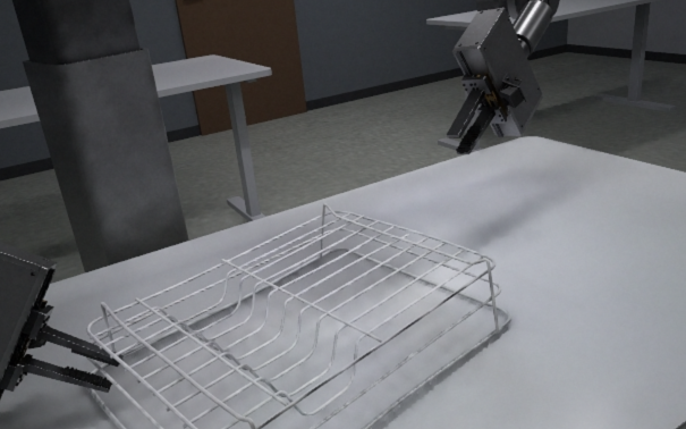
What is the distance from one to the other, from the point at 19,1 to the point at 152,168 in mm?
308

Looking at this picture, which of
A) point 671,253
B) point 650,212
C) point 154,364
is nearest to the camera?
point 154,364

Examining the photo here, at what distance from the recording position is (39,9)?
861 mm

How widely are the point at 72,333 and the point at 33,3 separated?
1.550 feet

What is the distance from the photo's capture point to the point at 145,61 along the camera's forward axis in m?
0.956

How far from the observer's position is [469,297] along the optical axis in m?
0.750

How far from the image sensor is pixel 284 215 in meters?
1.059

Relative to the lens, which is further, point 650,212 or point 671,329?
point 650,212

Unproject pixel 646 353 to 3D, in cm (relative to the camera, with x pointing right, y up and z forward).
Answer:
(31.5, -14.4, 63.0)

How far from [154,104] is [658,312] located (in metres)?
0.781

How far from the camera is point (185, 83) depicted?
2362 millimetres

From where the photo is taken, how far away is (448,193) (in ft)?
3.546

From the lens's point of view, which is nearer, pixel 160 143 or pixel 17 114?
pixel 160 143

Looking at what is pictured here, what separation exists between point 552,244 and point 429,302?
232 millimetres

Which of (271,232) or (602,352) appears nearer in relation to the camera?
(602,352)

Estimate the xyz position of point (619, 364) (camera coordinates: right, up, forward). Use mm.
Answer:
(282, -153, 618)

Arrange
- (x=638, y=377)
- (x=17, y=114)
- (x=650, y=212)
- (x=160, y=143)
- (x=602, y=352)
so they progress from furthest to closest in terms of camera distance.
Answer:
(x=17, y=114) > (x=160, y=143) > (x=650, y=212) > (x=602, y=352) > (x=638, y=377)

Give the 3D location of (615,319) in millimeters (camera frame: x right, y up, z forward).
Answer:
(309, -119, 690)

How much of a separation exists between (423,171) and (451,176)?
63mm

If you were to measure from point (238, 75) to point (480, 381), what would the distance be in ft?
6.643

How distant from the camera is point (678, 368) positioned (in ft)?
1.985

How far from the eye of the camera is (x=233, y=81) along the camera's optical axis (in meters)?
2.416

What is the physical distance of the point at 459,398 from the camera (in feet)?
1.947
